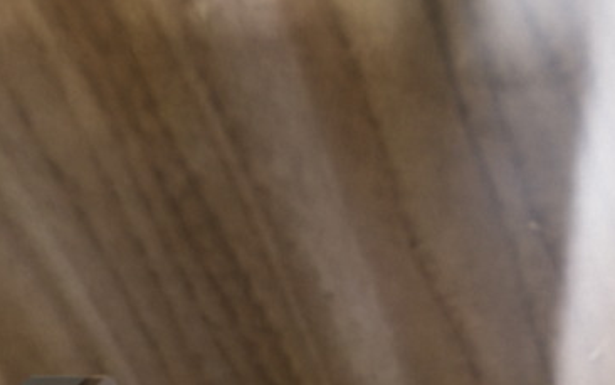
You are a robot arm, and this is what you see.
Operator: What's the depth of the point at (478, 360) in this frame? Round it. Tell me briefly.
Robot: The depth is 18 cm.
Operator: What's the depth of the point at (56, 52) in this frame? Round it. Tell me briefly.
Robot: The depth is 16 cm.
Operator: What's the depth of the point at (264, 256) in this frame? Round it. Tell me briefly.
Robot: The depth is 18 cm.
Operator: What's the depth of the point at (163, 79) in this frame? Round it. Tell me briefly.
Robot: The depth is 16 cm.
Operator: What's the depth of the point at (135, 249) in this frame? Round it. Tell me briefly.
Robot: The depth is 18 cm.
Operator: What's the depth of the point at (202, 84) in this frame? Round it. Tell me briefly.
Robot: The depth is 16 cm.
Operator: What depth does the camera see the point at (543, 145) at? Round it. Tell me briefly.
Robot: It's 16 cm away.
